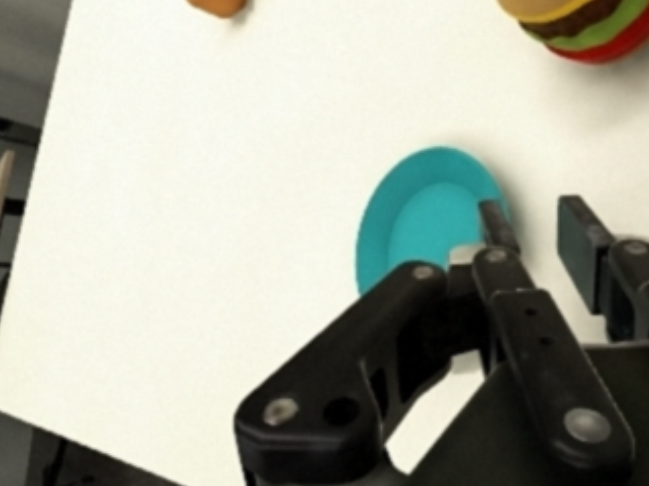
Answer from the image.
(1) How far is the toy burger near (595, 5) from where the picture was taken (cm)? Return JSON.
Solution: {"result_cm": 14.8}
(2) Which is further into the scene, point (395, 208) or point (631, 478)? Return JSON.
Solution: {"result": "point (395, 208)"}
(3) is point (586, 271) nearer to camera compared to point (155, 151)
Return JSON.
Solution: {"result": true}
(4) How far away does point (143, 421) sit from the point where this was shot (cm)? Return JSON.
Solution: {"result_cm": 49.8}
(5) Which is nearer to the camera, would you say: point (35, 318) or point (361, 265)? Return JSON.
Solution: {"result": "point (361, 265)"}
